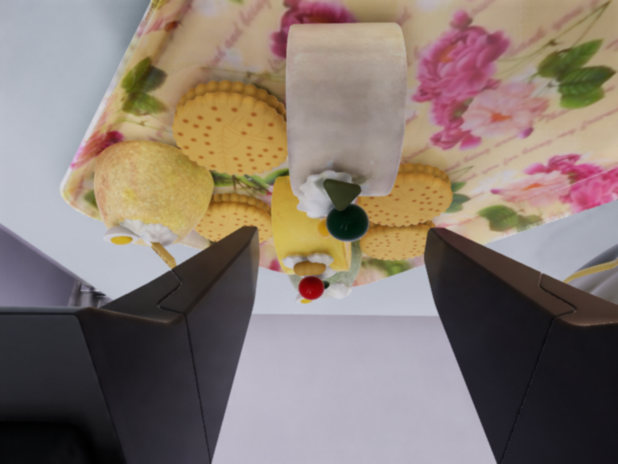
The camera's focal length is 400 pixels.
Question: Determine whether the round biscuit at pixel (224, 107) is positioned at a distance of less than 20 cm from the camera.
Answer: yes

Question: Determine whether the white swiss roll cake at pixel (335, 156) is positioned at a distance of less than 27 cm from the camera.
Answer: yes

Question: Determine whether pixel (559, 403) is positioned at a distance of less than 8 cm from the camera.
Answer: yes

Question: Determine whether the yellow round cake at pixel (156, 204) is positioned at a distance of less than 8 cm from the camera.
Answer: no

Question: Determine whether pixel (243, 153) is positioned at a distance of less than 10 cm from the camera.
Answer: no

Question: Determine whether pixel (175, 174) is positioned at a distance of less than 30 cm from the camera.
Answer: yes

